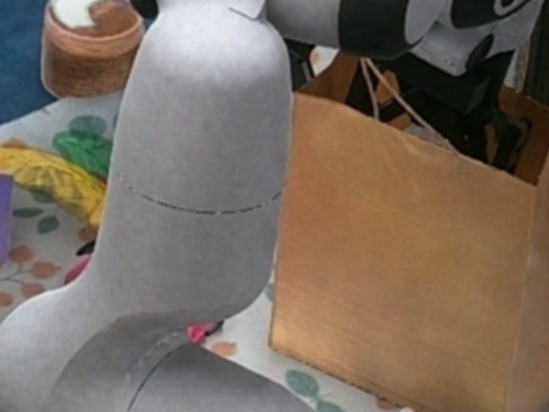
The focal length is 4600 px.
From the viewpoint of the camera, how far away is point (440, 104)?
3401mm

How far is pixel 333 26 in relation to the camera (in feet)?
9.26

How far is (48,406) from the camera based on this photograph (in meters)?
2.94

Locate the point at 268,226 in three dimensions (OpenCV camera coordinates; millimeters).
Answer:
(-3, 13, 2855)

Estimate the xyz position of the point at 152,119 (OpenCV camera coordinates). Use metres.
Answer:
(-0.074, -0.053, 2.805)

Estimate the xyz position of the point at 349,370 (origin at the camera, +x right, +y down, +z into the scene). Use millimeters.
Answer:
(58, 126, 3540)

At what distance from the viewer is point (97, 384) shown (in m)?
2.92

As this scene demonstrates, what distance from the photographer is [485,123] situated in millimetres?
3390

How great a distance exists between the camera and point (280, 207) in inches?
112.69

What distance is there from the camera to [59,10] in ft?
12.46

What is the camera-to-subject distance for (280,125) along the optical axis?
282.0 centimetres

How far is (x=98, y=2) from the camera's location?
3809mm
